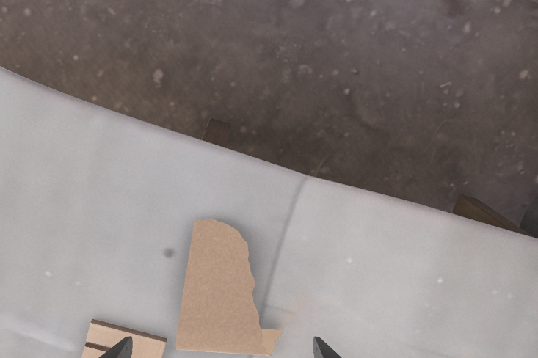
Please state the horizontal and vertical adjustment that aligns the gripper's axis with the brown torn paper scrap at (217, 249). Round it. Reply in plain English. The alignment correction needed for the brown torn paper scrap at (217, 249) in the gripper frame is 0.00 metres to the left and 0.03 metres up.
whats the distance gripper tips -> the spot at (234, 282)
Round it. Reply in plain English. The spot at (234, 282) sits 0.02 metres from the gripper's fingertips.
left/right + up/down from the gripper axis to the spot at (251, 311)
Round it. Reply in plain English. Aligning the claw with the spot at (251, 311) in the tool frame takes 0.01 metres to the right and 0.01 metres up.
